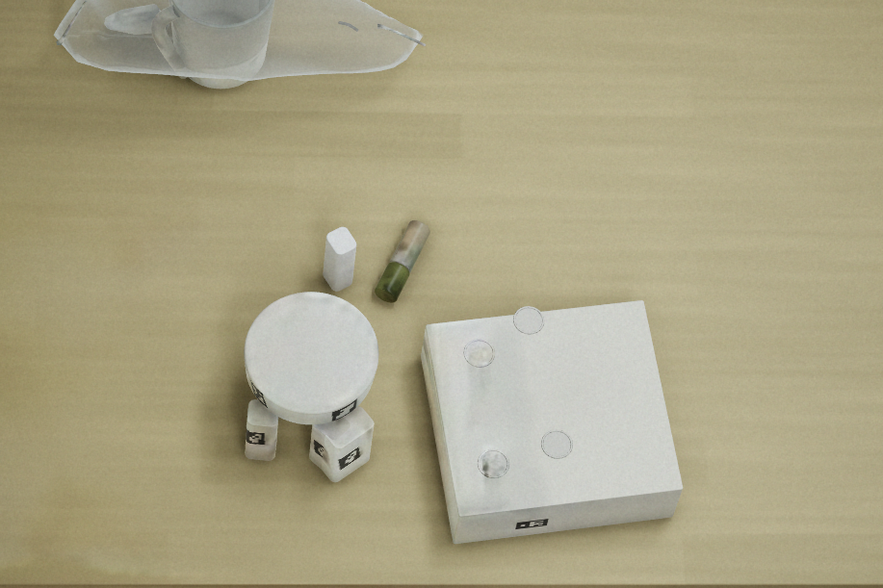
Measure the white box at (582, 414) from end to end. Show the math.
True size ≈ 18.1 cm
Edge pixels: (435, 440), (664, 400)
Size in the image = √((664 - 435)² + (440 - 400)²) = 232 px
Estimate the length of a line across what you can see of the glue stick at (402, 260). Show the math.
True size ≈ 7.3 cm
Edge pixels: (383, 300), (422, 222)
Size in the image = √((422 - 383)² + (300 - 222)²) = 87 px
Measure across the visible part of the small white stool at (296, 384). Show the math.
True size ≈ 9.2 cm
Edge pixels: (248, 382), (369, 389)
Size in the image = √((369 - 248)² + (389 - 382)²) = 121 px
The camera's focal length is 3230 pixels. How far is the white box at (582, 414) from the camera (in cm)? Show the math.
Depth = focal length · true size / size in the image = 3230 · 18.1 / 232 = 252.0 cm
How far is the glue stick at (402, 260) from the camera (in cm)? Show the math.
Depth = focal length · true size / size in the image = 3230 · 7.3 / 87 = 271.0 cm
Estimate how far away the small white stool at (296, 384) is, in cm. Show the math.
Depth = focal length · true size / size in the image = 3230 · 9.2 / 121 = 245.6 cm
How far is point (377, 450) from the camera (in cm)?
253.9
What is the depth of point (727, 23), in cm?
274.8
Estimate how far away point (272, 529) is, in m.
2.50
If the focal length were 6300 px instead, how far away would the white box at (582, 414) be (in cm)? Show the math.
Depth = focal length · true size / size in the image = 6300 · 18.1 / 232 = 491.5 cm
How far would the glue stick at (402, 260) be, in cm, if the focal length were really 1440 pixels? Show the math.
Depth = focal length · true size / size in the image = 1440 · 7.3 / 87 = 120.8 cm
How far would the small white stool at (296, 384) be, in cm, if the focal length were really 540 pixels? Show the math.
Depth = focal length · true size / size in the image = 540 · 9.2 / 121 = 41.1 cm
